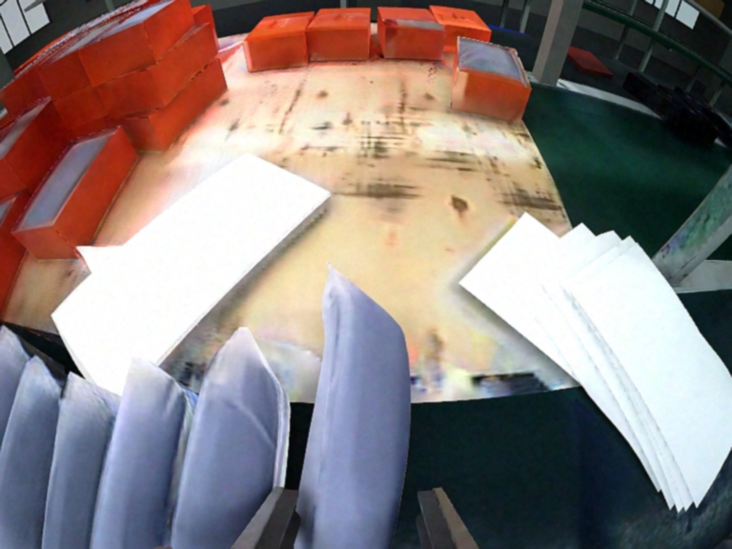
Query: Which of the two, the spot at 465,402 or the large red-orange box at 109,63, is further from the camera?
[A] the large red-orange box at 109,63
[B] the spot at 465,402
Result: A
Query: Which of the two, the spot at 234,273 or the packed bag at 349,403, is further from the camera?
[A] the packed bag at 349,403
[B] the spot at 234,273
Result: B
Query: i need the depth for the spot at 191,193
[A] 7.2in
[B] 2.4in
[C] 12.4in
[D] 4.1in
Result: C
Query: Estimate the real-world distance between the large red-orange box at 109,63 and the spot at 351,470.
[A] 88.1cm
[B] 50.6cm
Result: B
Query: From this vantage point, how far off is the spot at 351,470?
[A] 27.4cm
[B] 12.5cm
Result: B
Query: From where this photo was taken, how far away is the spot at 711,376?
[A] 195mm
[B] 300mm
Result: A
